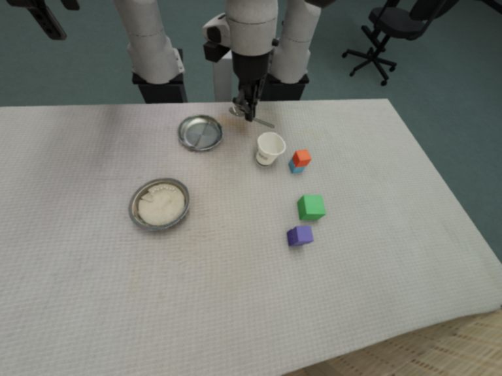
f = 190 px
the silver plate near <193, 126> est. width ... 140mm
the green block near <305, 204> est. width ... 68mm
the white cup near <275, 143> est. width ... 98mm
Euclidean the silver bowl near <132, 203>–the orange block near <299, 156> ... 434mm
